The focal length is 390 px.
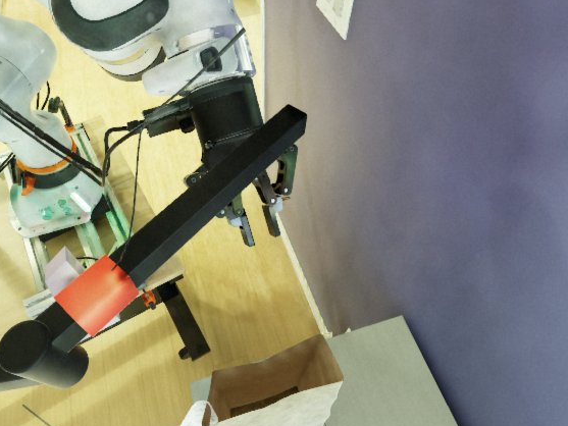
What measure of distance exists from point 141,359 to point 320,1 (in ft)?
4.549

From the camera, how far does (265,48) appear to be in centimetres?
126.3

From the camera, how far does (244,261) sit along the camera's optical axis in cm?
174.0

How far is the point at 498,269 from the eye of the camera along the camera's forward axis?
1.784 ft

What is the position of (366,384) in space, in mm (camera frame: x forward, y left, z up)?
(754, -155, -329)

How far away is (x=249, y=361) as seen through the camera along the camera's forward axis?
150.9 centimetres

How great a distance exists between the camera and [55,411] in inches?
53.69

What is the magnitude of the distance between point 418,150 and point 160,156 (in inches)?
66.31

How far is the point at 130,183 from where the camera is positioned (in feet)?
3.242

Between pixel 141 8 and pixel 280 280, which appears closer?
pixel 141 8

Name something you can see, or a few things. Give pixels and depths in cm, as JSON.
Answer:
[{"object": "brown paper bag", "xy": [287, 418], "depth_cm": 42.8}]

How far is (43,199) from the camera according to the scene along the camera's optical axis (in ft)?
2.586

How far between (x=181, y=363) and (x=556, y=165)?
4.659 ft

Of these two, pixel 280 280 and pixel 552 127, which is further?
pixel 280 280

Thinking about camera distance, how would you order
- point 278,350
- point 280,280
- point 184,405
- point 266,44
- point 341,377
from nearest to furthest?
1. point 341,377
2. point 266,44
3. point 184,405
4. point 278,350
5. point 280,280

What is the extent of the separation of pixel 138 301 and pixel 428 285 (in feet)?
3.741

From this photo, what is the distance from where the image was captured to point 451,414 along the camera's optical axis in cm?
73.7

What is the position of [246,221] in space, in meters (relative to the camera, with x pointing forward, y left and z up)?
(0.436, 0.044, -0.010)
